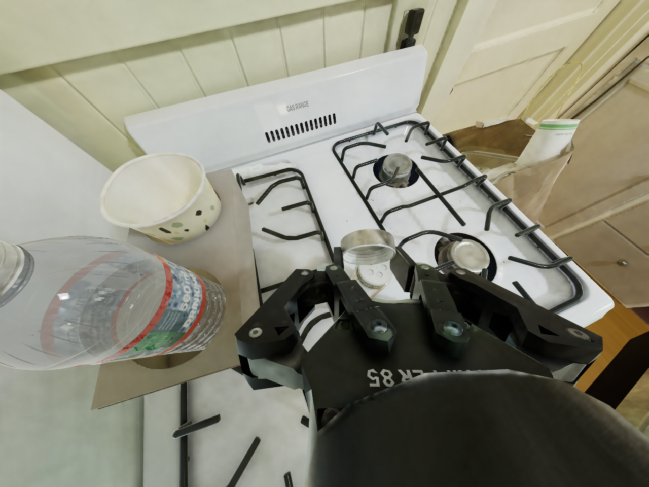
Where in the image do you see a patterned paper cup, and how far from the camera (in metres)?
[136, 189], 0.195 metres

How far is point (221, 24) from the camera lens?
0.928 ft

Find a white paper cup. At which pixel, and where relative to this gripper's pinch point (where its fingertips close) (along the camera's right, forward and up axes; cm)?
(543, 138), offset (47.6, 27.3, 25.6)

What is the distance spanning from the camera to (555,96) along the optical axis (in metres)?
0.947

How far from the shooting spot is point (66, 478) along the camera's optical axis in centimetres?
15.7

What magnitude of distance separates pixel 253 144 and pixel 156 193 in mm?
243

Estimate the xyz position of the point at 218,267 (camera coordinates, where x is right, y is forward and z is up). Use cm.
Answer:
(-10.2, 18.2, -2.3)

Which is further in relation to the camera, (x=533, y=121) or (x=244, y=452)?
(x=533, y=121)

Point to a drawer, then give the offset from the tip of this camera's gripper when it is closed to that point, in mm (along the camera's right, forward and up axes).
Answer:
(588, 250), offset (1566, 981, -31)

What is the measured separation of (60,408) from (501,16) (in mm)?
1224

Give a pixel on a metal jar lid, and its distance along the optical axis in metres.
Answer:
(370, 252), 0.179 metres

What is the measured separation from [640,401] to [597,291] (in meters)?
0.193

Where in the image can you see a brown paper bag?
(492, 133)

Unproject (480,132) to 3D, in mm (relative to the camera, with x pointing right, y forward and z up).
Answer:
(468, 567, 333)

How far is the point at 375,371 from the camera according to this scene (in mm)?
62

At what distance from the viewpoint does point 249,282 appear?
212mm

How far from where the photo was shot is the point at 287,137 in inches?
16.17

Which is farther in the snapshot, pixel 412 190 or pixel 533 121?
pixel 533 121

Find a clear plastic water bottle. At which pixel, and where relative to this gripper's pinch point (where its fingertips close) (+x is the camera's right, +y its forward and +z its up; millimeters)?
[148,306], offset (-128, -71, -21)

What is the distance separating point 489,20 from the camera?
0.579m

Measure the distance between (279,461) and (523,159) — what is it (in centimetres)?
76.5

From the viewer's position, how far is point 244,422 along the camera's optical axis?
21.7cm

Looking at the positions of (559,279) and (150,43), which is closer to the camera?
(150,43)
